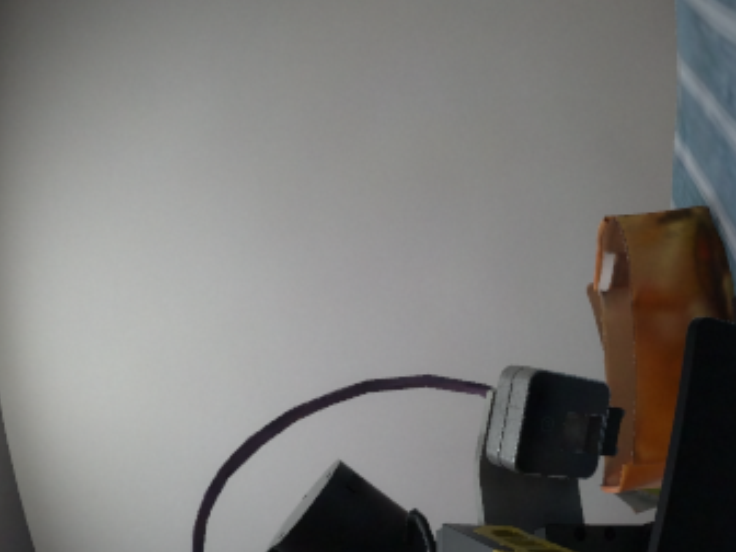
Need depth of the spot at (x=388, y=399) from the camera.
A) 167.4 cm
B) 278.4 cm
A) 167.4 cm
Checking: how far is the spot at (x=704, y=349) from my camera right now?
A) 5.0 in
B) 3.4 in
A) 5.0 in
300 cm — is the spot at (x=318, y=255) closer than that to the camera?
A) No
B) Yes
B) Yes
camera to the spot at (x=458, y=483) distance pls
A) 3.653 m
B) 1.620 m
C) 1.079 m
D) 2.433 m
B) 1.620 m
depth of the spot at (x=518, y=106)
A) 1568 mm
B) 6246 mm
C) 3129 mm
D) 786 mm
A) 1568 mm
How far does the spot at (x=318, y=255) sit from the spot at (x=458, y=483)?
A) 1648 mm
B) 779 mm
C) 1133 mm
B) 779 mm
